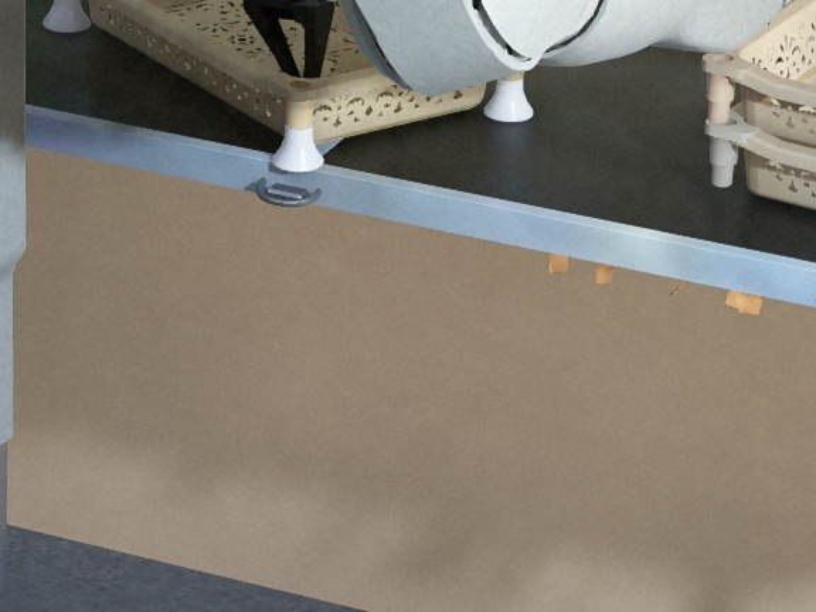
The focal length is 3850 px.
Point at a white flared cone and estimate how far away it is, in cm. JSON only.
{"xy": [306, 156], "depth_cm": 252.9}
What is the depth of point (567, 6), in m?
1.987
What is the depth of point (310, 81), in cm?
252.6
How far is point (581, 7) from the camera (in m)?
2.025
